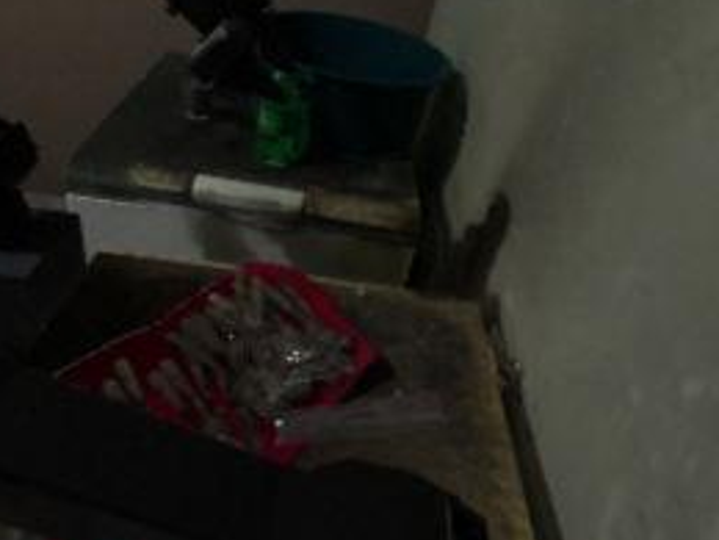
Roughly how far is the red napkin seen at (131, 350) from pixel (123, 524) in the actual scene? 44.8 cm
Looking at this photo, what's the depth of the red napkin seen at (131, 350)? 61.8 cm
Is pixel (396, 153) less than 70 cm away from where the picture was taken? No
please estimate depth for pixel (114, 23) 154.9 cm
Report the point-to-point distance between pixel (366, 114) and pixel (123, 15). 104.0 cm
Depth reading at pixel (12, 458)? 19.2 cm
